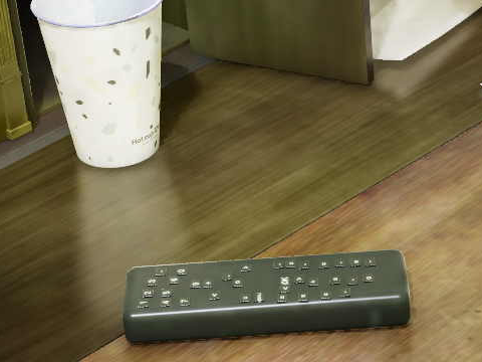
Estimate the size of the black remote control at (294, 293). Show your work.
Real size ≈ 16.5 cm
Edges: (122, 306), (408, 286)
Size in the image = √((408 − 122)² + (306 − 286)²) = 287 px
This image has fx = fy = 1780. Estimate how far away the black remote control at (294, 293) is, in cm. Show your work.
Depth = focal length × real size / size in the image = 1780 × 16.5 / 287 = 102.3 cm
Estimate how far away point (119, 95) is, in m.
1.187
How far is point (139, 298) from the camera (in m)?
1.036
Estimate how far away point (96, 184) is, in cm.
120.5
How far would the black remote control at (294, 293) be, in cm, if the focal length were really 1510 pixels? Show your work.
Depth = focal length × real size / size in the image = 1510 × 16.5 / 287 = 86.8 cm
